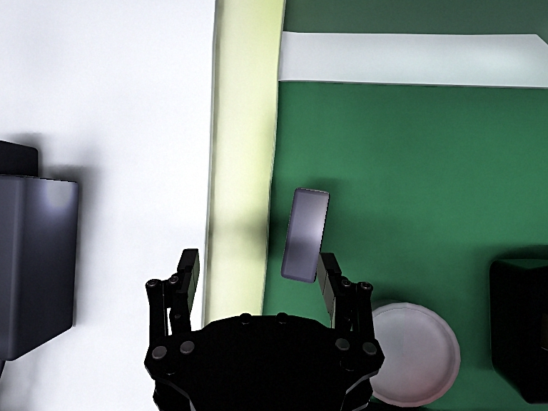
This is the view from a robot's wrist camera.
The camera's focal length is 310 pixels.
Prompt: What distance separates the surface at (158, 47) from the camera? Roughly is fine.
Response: Around 27 cm.

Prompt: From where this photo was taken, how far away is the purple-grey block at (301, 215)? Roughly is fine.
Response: Around 24 cm.

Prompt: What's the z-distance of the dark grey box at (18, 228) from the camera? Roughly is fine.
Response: Around 22 cm.

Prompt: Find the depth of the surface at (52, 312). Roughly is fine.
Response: Around 25 cm.

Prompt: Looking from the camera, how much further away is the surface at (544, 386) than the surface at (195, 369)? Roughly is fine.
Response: Around 14 cm.

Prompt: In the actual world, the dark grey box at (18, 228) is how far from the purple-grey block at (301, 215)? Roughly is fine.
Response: Around 21 cm.

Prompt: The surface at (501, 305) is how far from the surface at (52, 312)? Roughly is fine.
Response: Around 38 cm.

